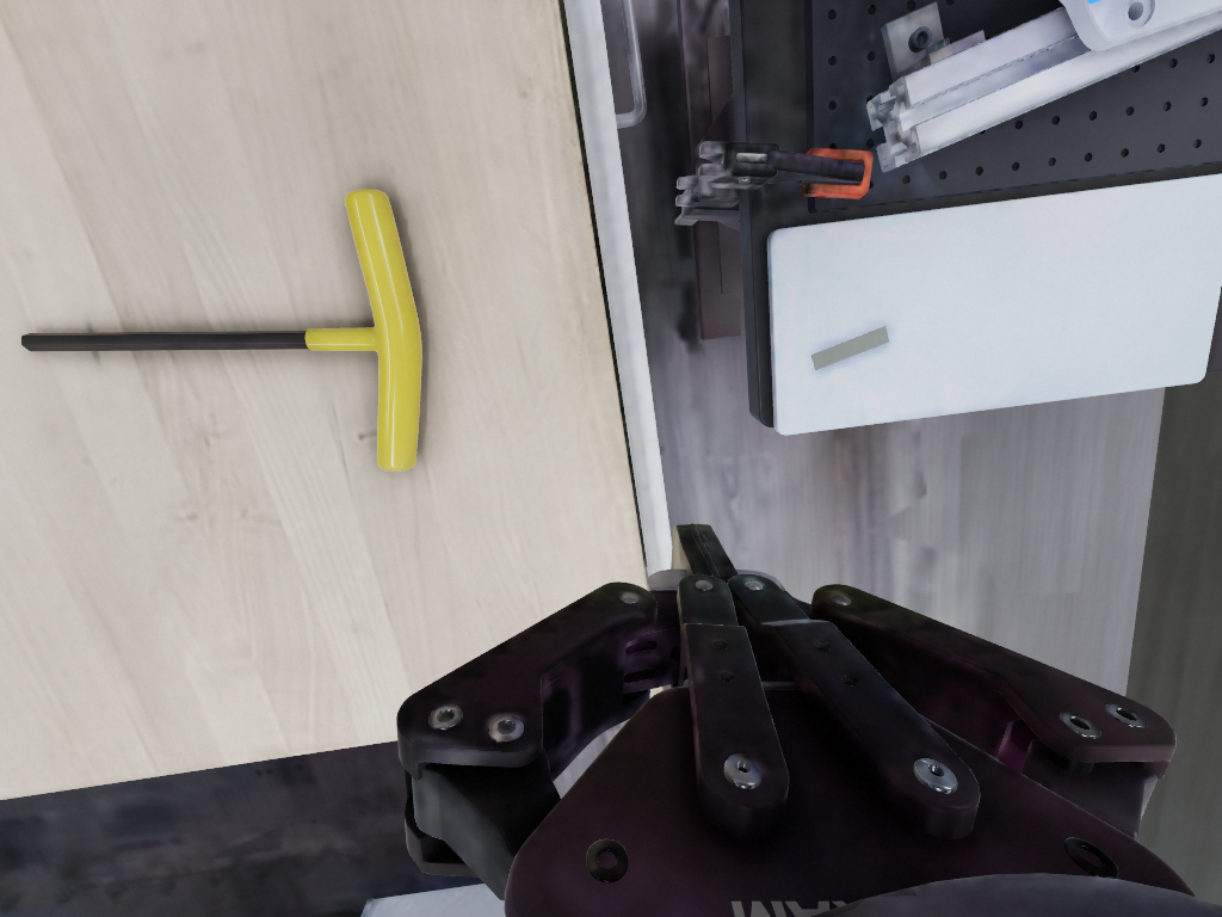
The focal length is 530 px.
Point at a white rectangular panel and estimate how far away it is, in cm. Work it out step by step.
Location: (1008, 290)
Opposite edges: (985, 203), (1011, 406)
Size in the image = √((1011 − 985)² + (406 − 203)²) = 205 px
True size ≈ 15.3 cm
Distance = focal length × true size / size in the image = 530 × 15.3 / 205 = 39.6 cm
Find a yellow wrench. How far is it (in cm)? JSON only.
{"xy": [399, 383], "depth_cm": 25.3}
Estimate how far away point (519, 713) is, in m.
0.084
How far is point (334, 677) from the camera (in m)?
0.318
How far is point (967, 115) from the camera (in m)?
0.316
